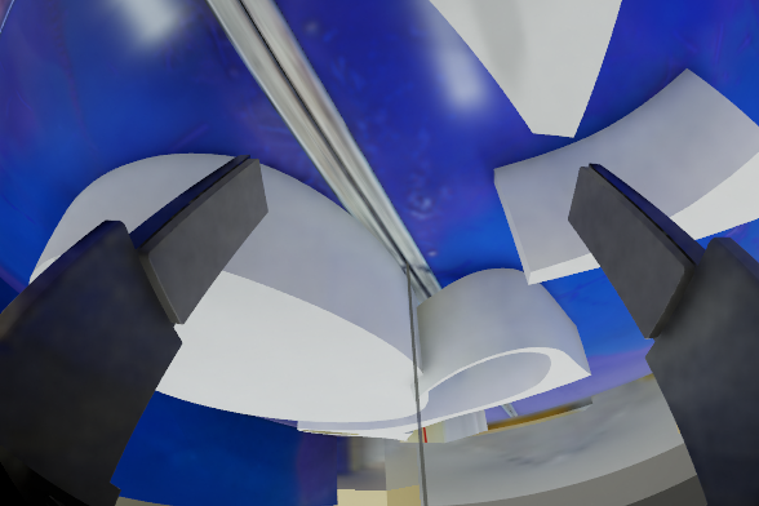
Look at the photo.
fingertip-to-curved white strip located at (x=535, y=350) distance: 31.7 cm
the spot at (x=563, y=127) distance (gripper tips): 8.2 cm
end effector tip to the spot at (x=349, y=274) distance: 19.9 cm
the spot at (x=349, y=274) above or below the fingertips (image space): below
